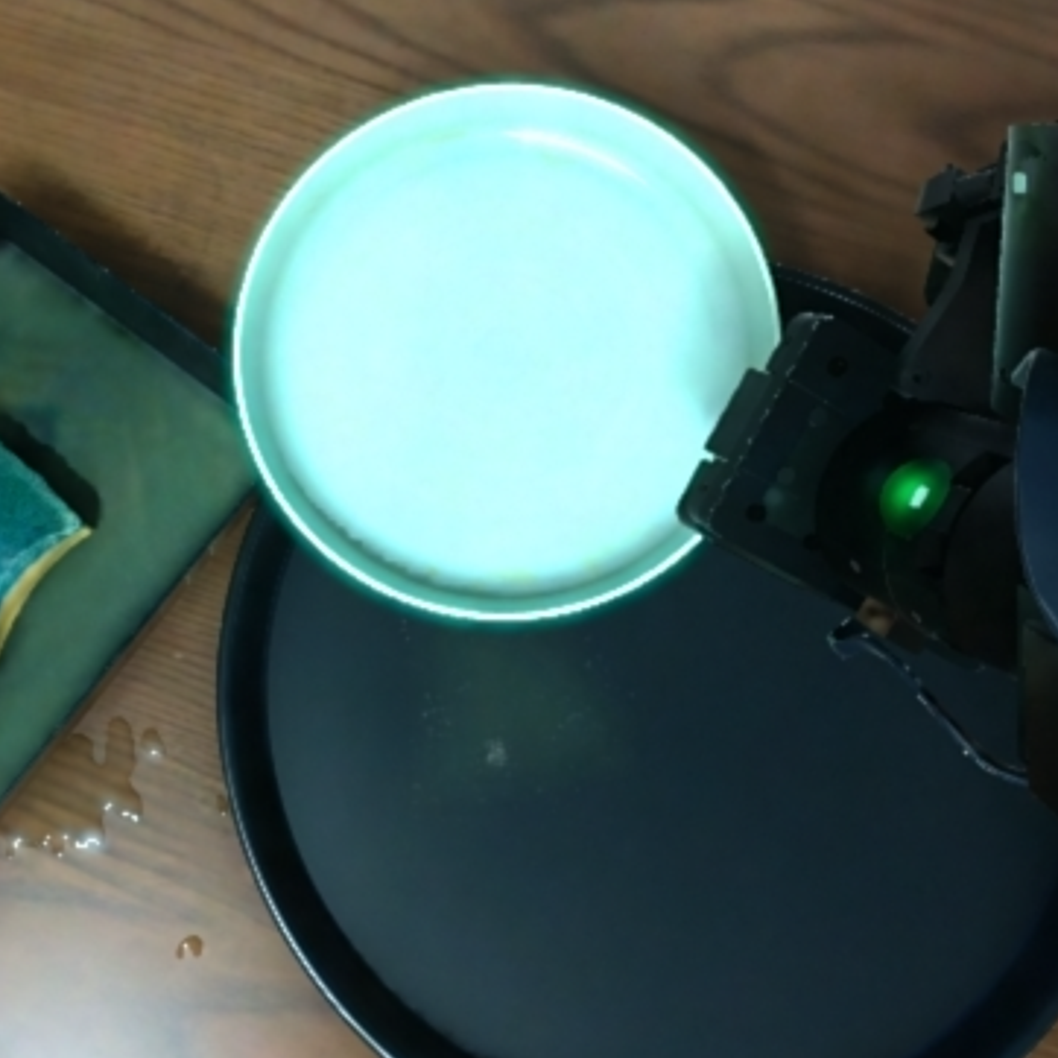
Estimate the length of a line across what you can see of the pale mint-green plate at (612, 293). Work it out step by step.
Physical size ≈ 18.6 cm
Opposite edges: (396, 595), (596, 99)
Size in pixels = √((596 − 396)² + (595 − 99)²) = 535 px
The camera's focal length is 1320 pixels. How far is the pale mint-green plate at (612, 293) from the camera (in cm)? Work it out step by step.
Distance = focal length × physical size ÷ size in pixels = 1320 × 18.6 ÷ 535 = 45.9 cm
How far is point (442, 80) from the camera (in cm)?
60.8
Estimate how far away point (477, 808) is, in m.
0.526
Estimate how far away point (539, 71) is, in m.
0.608
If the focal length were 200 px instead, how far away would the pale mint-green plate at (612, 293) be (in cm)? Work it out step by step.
Distance = focal length × physical size ÷ size in pixels = 200 × 18.6 ÷ 535 = 7.0 cm
